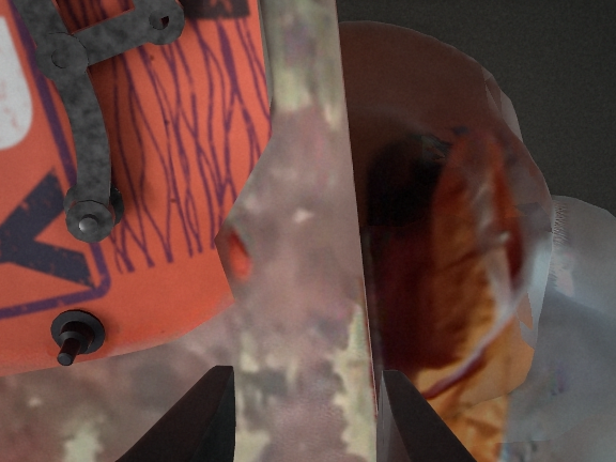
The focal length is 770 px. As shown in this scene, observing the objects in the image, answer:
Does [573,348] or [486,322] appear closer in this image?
[486,322]

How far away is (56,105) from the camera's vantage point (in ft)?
0.585

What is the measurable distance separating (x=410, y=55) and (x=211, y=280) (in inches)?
24.31

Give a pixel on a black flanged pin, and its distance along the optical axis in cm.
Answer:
(72, 335), 20.2 cm

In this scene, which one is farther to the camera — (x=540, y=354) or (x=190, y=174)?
(x=540, y=354)

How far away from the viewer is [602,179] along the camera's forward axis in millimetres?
1009

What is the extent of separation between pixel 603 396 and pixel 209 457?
0.569 metres

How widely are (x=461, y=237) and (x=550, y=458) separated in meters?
0.184

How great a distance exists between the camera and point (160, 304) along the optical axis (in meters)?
0.205

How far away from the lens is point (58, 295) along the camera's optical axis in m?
0.204

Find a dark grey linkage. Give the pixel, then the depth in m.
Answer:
[90, 129], 0.171 m

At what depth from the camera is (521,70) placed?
941 millimetres

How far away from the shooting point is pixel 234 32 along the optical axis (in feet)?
0.554

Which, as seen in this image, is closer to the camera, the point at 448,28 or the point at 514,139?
the point at 514,139

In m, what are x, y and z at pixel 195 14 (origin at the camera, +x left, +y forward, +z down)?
(0.024, 0.167, -0.047)

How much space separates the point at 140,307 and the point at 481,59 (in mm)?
809

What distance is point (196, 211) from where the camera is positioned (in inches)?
7.50

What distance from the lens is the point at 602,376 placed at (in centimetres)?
60.8

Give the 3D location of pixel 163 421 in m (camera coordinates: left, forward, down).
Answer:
(0.017, 0.090, 0.022)
